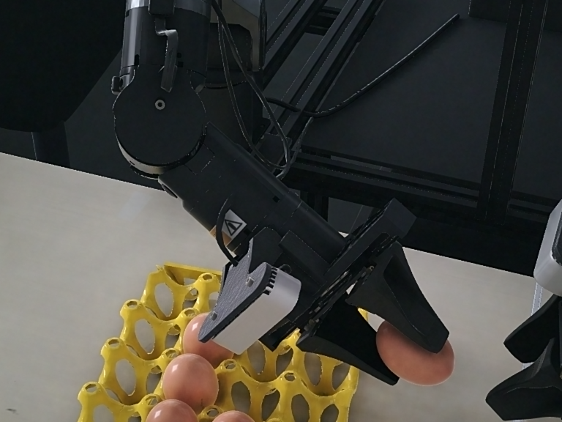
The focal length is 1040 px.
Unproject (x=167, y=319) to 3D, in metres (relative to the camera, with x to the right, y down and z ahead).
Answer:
(-0.100, 0.096, 0.911)

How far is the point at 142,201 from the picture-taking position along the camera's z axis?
3.460 feet

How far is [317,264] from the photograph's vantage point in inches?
26.09

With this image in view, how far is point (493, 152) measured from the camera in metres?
1.005

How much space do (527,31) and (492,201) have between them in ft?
0.644

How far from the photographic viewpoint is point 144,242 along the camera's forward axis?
1005 mm

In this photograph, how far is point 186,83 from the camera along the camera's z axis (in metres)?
0.665

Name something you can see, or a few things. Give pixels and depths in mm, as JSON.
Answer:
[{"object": "yellow egg tray", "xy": [123, 415], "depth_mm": 799}]

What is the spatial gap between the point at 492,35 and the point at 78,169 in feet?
4.122

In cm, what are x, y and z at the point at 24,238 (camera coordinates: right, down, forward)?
(-25.0, 2.7, 100.7)

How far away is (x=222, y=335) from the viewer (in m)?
0.638

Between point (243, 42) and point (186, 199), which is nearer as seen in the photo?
point (186, 199)

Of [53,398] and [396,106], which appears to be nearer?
[53,398]

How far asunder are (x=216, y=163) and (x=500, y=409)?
244mm

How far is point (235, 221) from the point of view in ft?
2.184

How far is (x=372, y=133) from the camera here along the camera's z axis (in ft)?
3.835

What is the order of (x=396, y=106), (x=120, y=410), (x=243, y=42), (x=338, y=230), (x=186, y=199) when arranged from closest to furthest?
(x=186, y=199) → (x=120, y=410) → (x=243, y=42) → (x=396, y=106) → (x=338, y=230)

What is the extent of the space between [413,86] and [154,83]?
63.9cm
